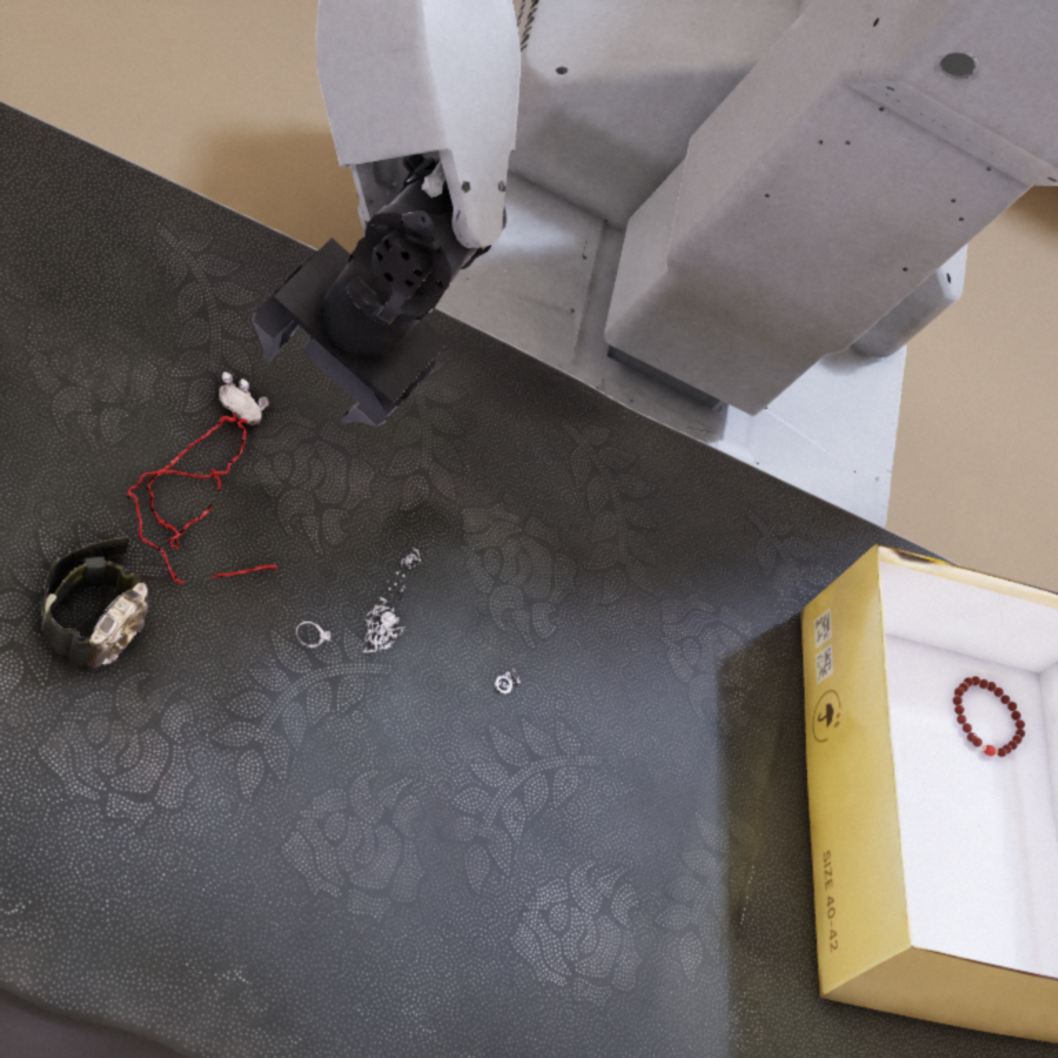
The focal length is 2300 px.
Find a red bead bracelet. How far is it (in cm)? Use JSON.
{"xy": [1018, 740], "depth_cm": 181.6}
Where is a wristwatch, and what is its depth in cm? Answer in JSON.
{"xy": [116, 617], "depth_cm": 144.2}
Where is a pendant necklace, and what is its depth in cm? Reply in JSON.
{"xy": [230, 394], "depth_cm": 160.6}
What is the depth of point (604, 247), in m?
2.148
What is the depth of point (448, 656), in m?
1.606
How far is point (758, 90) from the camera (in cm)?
191.3
